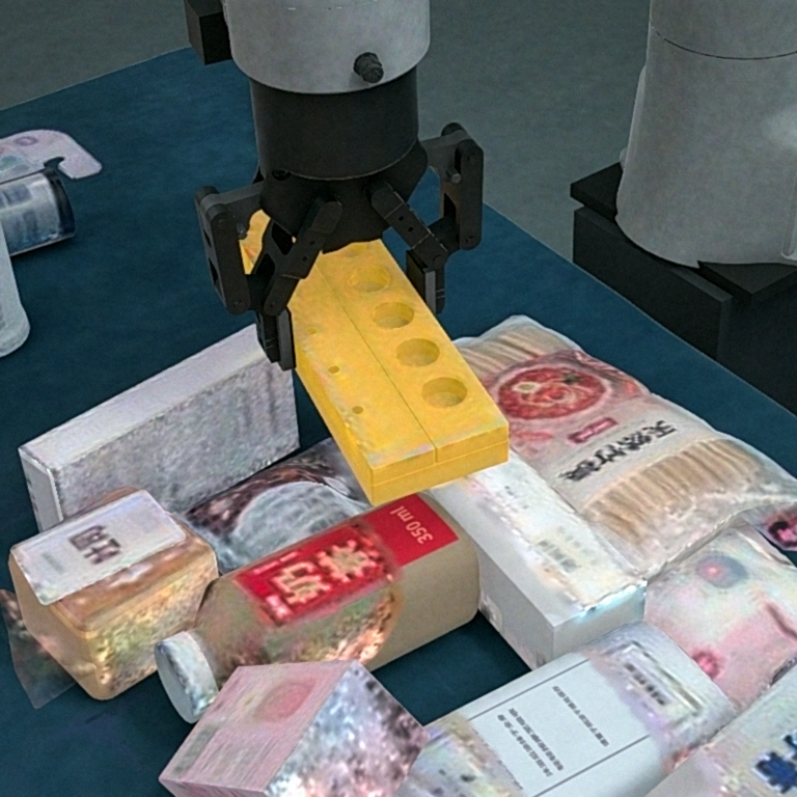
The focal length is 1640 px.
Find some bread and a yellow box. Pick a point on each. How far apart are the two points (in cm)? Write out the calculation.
Bread: at (97, 619), depth ≈ 76.1 cm
Yellow box: at (348, 323), depth ≈ 81.0 cm
Gap across the image ≈ 18.1 cm
Depth gap = 81.0 − 76.1 = 4.9 cm
Distance = √(gap across the image² + depth gap²) = √(18.1² + 4.9²) = 18.8 cm
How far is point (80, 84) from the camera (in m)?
1.29
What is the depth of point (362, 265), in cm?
84.5
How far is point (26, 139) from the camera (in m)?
1.22
